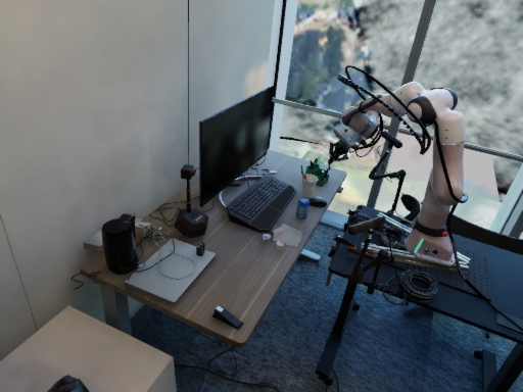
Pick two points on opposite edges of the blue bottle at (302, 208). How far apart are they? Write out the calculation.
Physical size ~ 11.0 cm
Edges: (301, 219), (304, 198)
Apparent size = sqrt((304 - 301)**2 + (219 - 198)**2) = 21 px
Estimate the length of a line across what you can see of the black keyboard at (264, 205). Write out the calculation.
Physical size ~ 23.7 cm
Edges: (243, 191), (280, 216)
Apparent size = sqrt((280 - 243)**2 + (216 - 191)**2) = 45 px
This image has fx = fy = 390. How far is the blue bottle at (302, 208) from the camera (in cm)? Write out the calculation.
Distance = focal length * physical size / apparent size = 390 * 11.0 / 21 = 204.3 cm
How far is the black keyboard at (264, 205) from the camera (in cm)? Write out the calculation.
Distance = focal length * physical size / apparent size = 390 * 23.7 / 45 = 205.4 cm
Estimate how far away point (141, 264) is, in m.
1.546
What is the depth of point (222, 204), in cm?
198.6
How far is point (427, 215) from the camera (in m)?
1.644
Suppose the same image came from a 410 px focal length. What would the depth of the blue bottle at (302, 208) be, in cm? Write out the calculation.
Distance = focal length * physical size / apparent size = 410 * 11.0 / 21 = 214.8 cm
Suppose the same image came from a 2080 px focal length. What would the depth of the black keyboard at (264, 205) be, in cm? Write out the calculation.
Distance = focal length * physical size / apparent size = 2080 * 23.7 / 45 = 1095.5 cm
